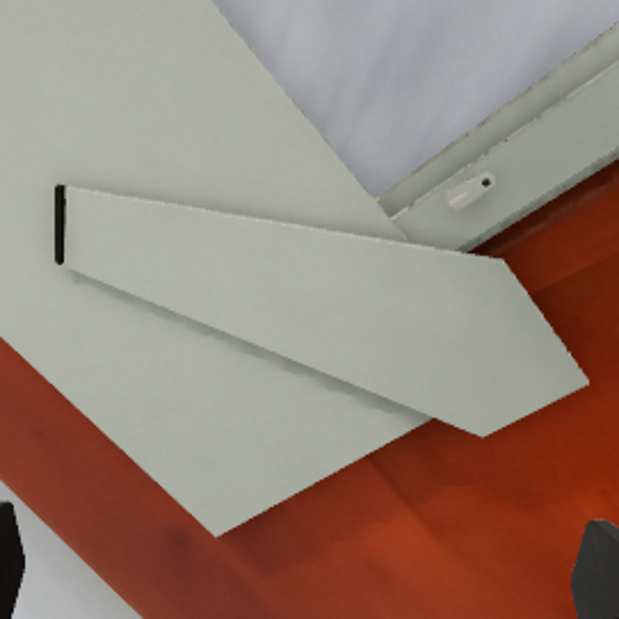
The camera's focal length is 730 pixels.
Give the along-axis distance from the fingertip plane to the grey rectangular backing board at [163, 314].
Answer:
22.4 centimeters
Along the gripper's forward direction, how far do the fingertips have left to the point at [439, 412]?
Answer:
19.0 centimeters
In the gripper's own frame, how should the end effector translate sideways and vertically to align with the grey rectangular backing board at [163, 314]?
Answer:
left 6.9 centimeters, down 6.7 centimeters
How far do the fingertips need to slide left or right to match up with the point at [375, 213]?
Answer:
right 2.7 centimeters
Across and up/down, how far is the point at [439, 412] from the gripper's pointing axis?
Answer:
right 6.0 centimeters, down 9.9 centimeters
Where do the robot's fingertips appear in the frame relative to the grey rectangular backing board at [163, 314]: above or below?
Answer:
below
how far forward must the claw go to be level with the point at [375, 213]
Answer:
20.1 centimeters
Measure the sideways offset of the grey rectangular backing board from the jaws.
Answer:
left 6.9 centimeters
